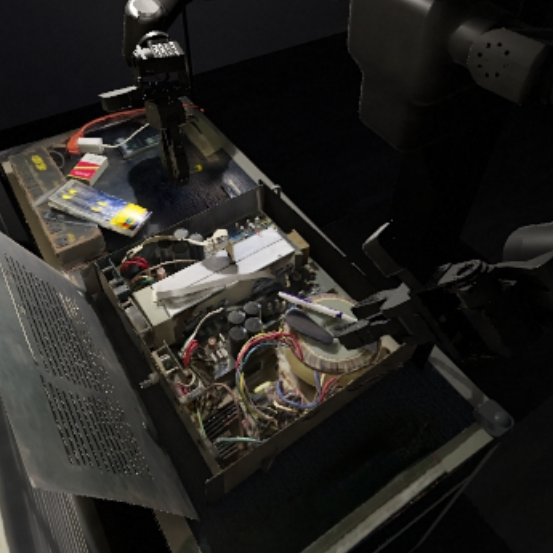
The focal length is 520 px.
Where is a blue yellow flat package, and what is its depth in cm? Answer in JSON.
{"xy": [121, 213], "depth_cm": 110.2}
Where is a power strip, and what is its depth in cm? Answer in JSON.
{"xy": [80, 238], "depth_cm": 104.8}
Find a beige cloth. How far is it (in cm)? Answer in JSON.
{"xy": [209, 138], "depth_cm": 135.0}
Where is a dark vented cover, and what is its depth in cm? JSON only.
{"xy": [45, 470], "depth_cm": 46.1}
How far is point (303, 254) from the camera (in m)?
1.002
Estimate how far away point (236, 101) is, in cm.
292.0
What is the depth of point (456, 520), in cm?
139.3
